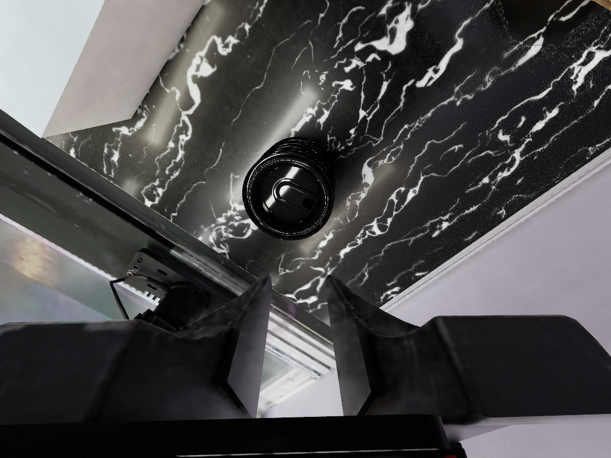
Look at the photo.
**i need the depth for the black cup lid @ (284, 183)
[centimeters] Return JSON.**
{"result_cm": 26}

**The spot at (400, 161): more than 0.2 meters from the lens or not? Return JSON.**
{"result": true}

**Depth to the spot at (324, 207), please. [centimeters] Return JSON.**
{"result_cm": 25}

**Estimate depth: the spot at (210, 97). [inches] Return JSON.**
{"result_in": 11}

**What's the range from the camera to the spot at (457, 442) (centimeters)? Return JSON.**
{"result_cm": 7}

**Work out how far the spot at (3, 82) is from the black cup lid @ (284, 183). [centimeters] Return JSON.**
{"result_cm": 22}

